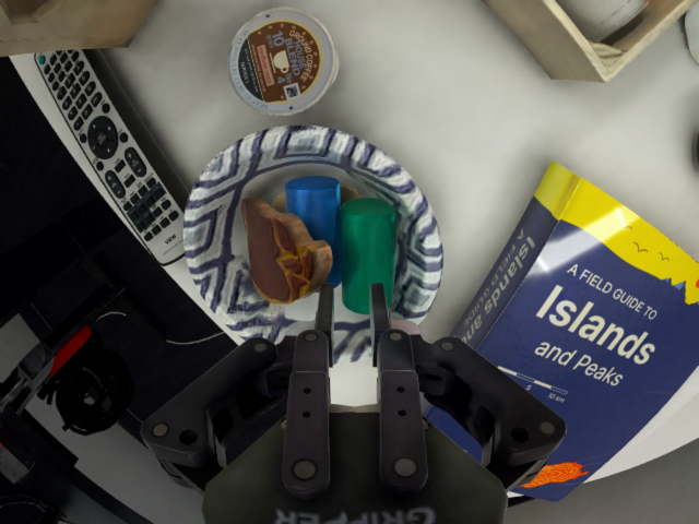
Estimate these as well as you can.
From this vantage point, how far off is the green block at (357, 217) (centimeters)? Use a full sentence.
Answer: The green block at (357, 217) sits 17.7 cm from the camera.
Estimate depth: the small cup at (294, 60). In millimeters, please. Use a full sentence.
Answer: The small cup at (294, 60) is at a depth of 137 mm.
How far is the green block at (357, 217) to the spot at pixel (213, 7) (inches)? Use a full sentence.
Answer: The straight-line distance between the green block at (357, 217) and the spot at pixel (213, 7) is 6.0 in.
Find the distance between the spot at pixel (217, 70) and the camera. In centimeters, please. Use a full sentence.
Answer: In this image, the depth of the spot at pixel (217, 70) is roughly 18.4 cm.
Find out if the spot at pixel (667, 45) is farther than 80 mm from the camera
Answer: Yep.
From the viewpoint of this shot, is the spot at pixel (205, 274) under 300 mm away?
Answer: Yep.
